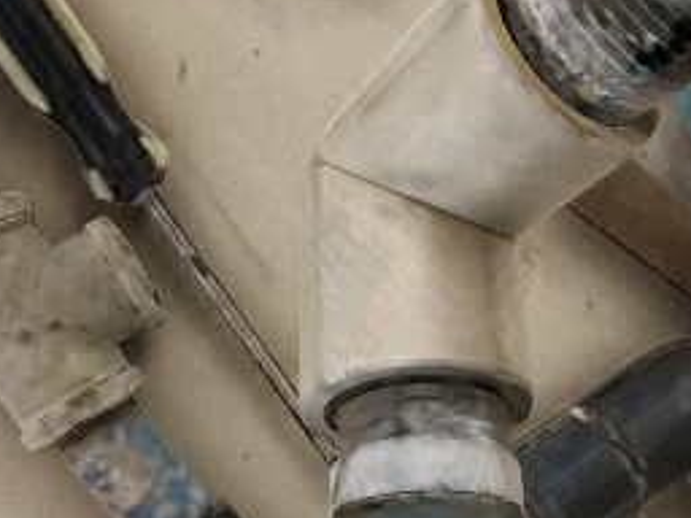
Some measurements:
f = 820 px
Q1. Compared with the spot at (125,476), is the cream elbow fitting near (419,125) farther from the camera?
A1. No

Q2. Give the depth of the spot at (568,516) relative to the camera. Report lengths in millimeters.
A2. The camera is 196 mm from the spot at (568,516).

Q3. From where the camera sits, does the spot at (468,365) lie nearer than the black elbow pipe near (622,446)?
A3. Yes

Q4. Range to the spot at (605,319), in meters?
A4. 0.241 m or so.

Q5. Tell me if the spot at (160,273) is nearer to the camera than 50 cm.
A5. Yes

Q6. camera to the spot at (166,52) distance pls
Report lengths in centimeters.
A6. Looks like 22.7 cm.

